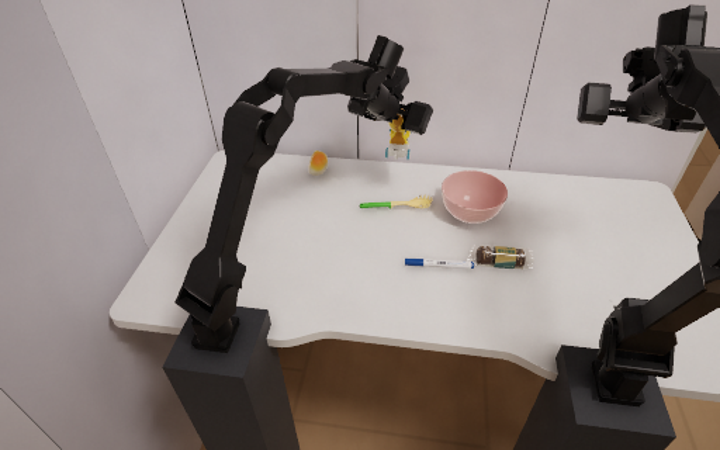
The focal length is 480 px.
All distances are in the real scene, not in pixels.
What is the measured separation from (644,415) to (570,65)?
2.403 feet

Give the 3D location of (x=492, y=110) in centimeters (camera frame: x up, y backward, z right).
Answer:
(28.0, -116.8, 32.5)

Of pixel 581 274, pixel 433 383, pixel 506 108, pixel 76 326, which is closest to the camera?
pixel 76 326

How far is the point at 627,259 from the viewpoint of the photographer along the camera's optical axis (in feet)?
3.348

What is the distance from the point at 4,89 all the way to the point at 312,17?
63.2cm

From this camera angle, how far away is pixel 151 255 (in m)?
1.051

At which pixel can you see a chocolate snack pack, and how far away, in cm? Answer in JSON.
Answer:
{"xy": [502, 262], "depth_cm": 99.6}

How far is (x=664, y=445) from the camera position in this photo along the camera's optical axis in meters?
0.717

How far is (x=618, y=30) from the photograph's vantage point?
100.6 cm

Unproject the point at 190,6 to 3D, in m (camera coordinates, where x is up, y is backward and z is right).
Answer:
(0.508, -1.108, -0.393)

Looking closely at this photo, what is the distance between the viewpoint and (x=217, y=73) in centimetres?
121.3

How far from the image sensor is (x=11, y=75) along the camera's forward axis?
0.691 meters

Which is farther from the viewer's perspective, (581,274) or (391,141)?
(391,141)

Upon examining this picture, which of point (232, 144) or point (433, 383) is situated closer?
point (232, 144)

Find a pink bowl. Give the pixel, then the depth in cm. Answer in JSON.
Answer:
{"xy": [490, 196], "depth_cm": 114.1}

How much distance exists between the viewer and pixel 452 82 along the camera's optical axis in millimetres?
1137

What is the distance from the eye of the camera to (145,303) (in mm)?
952

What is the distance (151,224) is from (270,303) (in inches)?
14.29

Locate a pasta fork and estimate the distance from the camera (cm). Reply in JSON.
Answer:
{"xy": [419, 203], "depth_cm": 116.6}

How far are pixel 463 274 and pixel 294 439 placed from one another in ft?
2.008
